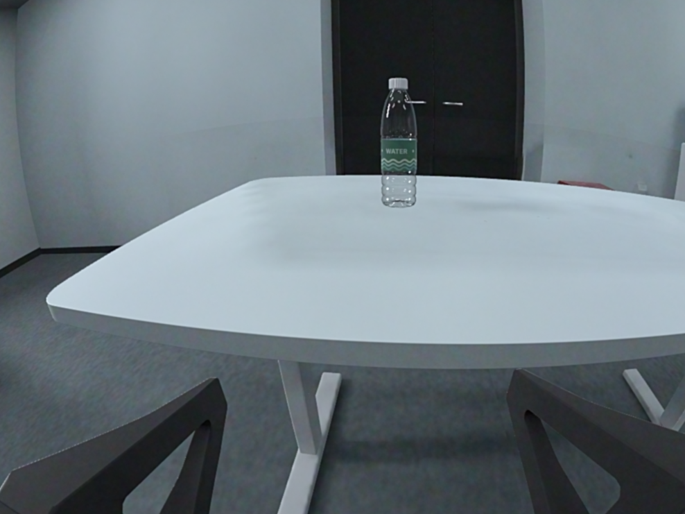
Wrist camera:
Estimate how far from the lens the clear water bottle located at (392, 131) is. Report lengths in mm. Format: JSON
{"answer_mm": 540}
Am I right that the spot at (260, 446) is closer to the camera than the spot at (247, 502), or not? Format: JSON
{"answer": false}
For the spot at (82, 346) and the spot at (134, 404), which is farther from the camera? Format: JSON
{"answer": "spot at (82, 346)"}
How far away from the viewer does the spot at (568, 204) sit, in mm? Format: JSON
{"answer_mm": 622}
How far is the spot at (523, 331) from where the picture was taken, in mm? Format: JSON
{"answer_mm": 235}
